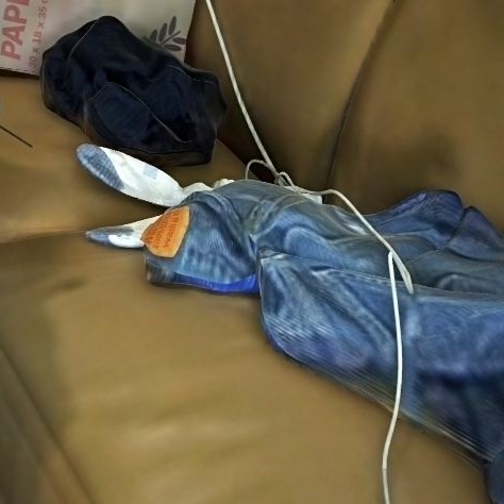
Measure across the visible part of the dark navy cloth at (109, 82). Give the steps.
Actual size ≈ 25.6 cm
Endpoints: (49, 48), (214, 143)
Size in the image = √((214 - 49)² + (143 - 48)²) = 190 px
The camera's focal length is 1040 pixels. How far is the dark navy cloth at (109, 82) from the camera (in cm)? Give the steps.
Distance from the camera = focal length · actual size / size in the image = 1040 · 25.6 / 190 = 140.1 cm
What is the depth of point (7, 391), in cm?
99.0
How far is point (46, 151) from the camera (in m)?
1.334
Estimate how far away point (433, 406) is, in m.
0.952
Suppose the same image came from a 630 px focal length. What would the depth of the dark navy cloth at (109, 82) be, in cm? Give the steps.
Distance from the camera = focal length · actual size / size in the image = 630 · 25.6 / 190 = 84.9 cm
